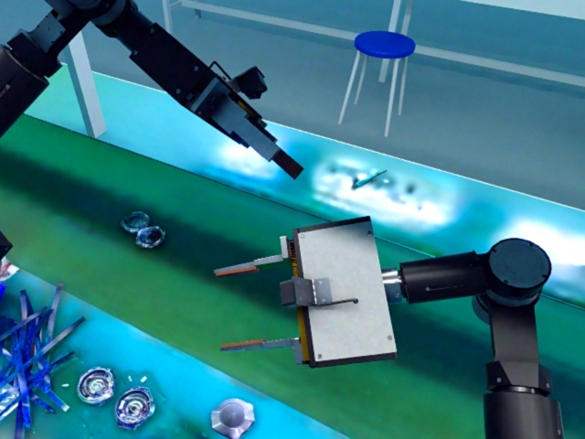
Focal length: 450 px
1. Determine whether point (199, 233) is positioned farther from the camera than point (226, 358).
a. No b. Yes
b.
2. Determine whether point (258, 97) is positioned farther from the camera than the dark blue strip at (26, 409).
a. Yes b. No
b.
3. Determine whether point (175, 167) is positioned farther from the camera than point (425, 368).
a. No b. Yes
b.
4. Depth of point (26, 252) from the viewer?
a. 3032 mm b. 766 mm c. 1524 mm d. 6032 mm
b.
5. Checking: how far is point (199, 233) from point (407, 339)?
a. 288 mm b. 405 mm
b.
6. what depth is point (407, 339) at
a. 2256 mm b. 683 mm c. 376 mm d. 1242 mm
b.
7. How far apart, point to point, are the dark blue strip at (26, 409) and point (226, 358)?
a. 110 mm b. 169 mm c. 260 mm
c.
